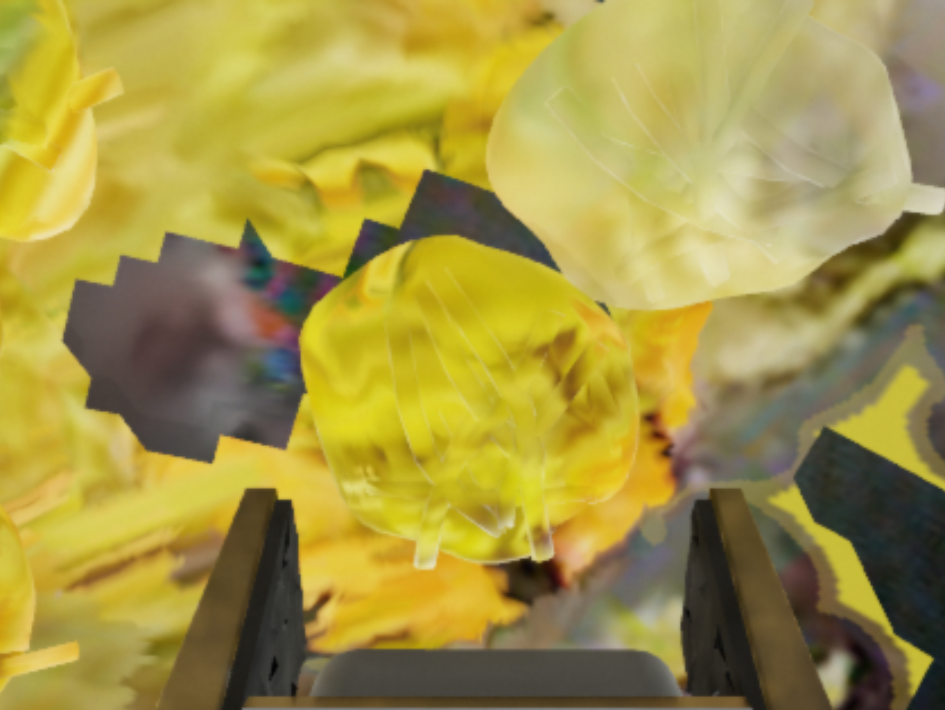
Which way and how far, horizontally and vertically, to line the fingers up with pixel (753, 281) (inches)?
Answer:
The offset is 1.5 inches right and 1.0 inches up.
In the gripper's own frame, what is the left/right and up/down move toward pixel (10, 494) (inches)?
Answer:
Aligning the claw with pixel (10, 494) in the gripper's frame takes 3.0 inches left and 0.4 inches down.
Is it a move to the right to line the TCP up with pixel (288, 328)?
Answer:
No
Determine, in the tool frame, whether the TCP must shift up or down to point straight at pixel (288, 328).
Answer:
For pointing at pixel (288, 328), the required vertical shift in the gripper's own frame is up.
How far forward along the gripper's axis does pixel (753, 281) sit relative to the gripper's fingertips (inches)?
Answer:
About 1.4 inches.
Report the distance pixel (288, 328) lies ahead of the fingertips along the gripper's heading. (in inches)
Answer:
It's 2.0 inches.
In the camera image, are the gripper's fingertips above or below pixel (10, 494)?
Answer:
In the camera image, the gripper's fingertips are below pixel (10, 494).
